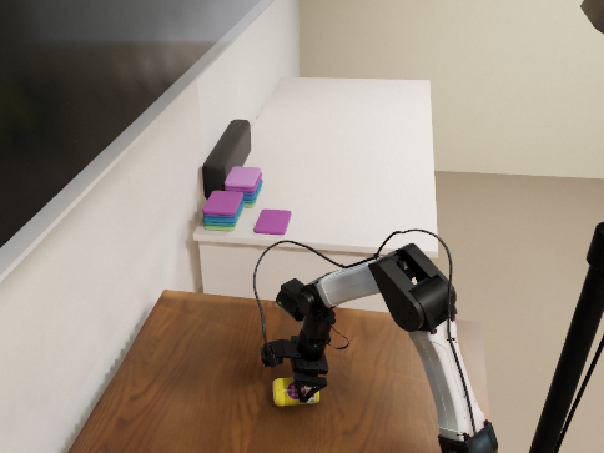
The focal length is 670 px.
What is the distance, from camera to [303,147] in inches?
103.03

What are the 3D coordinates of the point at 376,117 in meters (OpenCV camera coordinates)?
(0.312, -0.461, 2.891)

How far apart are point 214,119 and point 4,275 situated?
50.99 inches

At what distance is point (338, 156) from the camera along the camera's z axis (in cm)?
254.0

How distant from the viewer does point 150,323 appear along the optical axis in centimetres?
164.5

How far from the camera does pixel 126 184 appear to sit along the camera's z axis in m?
1.631

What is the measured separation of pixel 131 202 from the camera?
1.670 meters

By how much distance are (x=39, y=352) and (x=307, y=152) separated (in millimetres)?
1507

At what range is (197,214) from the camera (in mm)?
2229

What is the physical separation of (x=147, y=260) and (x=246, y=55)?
1216 millimetres

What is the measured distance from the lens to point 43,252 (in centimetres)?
125.9

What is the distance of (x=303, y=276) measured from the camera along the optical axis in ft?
6.822

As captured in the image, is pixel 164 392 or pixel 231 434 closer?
pixel 231 434

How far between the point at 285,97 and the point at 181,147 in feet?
3.963

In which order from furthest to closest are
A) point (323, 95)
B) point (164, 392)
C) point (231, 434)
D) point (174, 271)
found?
1. point (323, 95)
2. point (174, 271)
3. point (164, 392)
4. point (231, 434)

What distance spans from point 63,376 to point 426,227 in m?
1.168

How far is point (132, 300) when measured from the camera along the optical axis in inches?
67.81

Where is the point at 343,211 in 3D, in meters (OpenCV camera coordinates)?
(0.132, -0.048, 2.160)

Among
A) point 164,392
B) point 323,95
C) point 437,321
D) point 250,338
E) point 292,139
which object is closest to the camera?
point 437,321

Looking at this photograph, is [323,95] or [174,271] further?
[323,95]

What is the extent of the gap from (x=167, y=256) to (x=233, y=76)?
2.934ft

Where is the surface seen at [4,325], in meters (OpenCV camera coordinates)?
(-0.531, 0.175, 1.145)
